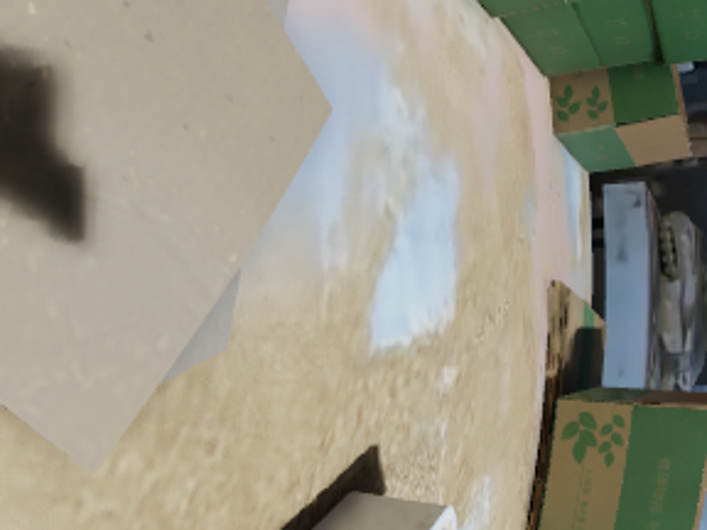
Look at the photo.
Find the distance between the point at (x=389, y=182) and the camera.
Roughly 376 mm from the viewpoint.
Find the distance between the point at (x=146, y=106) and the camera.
Roughly 202 mm from the viewpoint.
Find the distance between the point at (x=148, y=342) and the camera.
Roughly 205 mm from the viewpoint.
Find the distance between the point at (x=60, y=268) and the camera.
Roughly 175 mm from the viewpoint.
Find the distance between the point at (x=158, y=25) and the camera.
Roughly 208 mm from the viewpoint.
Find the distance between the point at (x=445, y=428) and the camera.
Roughly 441 mm from the viewpoint.
